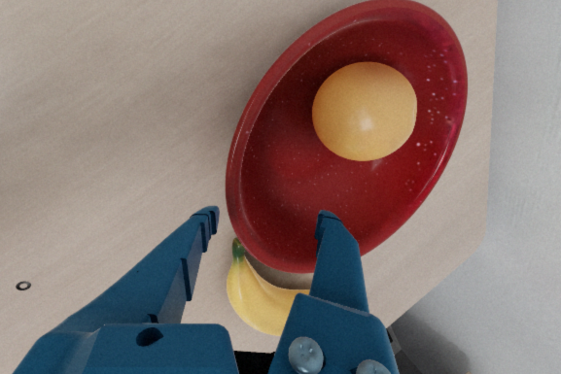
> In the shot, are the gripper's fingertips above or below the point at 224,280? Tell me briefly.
In the shot, the gripper's fingertips are above the point at 224,280.
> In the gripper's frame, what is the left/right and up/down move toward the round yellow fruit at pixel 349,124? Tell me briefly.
It's 2.2 in right and 0.9 in up.
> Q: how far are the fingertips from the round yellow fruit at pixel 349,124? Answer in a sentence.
From the end effector fingertips to the round yellow fruit at pixel 349,124 it is 2.9 in.
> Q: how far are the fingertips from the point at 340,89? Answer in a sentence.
From the end effector fingertips to the point at 340,89 it is 3.3 in.
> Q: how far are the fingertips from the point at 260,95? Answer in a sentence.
From the end effector fingertips to the point at 260,95 it is 1.9 in.
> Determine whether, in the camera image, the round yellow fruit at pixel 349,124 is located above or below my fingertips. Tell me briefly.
The round yellow fruit at pixel 349,124 appears above the fingertips in the camera image.
